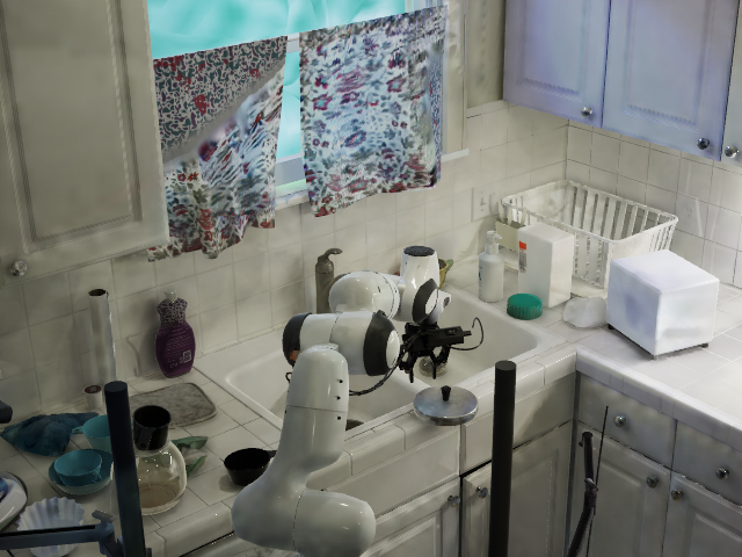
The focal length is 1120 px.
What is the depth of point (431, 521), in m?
2.763
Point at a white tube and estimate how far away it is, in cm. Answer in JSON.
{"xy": [102, 331], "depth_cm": 264.8}
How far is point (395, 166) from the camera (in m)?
3.049
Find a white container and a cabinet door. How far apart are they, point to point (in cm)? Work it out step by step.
White container: at (540, 274), depth ~ 312.7 cm
Cabinet door: at (575, 58), depth ~ 306.9 cm
Difference across the image ~ 59.9 cm
Depth difference = 312.7 - 306.9 = 5.8 cm
Total distance = sqrt(difference across the image**2 + depth difference**2) = sqrt(59.9**2 + 5.8**2) = 60.2 cm
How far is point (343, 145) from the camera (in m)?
2.949
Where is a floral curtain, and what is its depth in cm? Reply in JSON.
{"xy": [346, 78], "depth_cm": 289.7}
